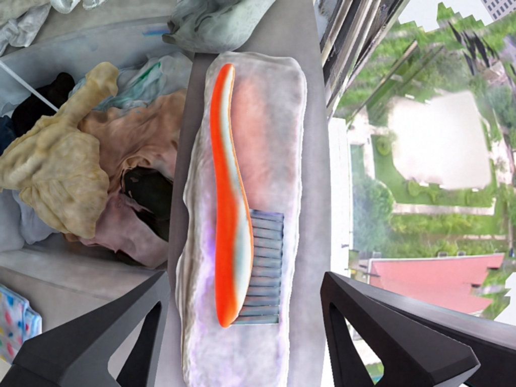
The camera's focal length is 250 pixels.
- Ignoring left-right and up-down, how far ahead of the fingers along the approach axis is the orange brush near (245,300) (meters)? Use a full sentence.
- The approach-axis offset between the TCP and the orange brush near (245,300) is 0.021 meters.
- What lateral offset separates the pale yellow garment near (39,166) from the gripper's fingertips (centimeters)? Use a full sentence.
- The off-center distance of the pale yellow garment near (39,166) from the gripper centerline is 27.2 centimeters to the left.
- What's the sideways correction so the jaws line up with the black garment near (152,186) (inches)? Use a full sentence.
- Laterally, the black garment near (152,186) lies away from the gripper tips by 4.6 inches to the left.
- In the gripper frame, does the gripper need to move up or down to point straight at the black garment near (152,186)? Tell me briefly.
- Shift down.
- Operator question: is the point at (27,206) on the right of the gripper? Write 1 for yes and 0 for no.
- 0
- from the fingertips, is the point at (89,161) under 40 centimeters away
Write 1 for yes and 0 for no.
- 1
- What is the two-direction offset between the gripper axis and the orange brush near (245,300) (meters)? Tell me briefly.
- It's 0.001 meters to the left and 0.034 meters down.
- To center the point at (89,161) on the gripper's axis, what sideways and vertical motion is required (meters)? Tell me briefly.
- Move 0.187 meters to the left and 0.016 meters up.
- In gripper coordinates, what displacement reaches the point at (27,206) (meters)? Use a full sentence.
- Move the gripper 0.366 meters to the left, 0.055 meters down and 0.182 meters forward.
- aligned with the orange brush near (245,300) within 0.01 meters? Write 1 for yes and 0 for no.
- 0
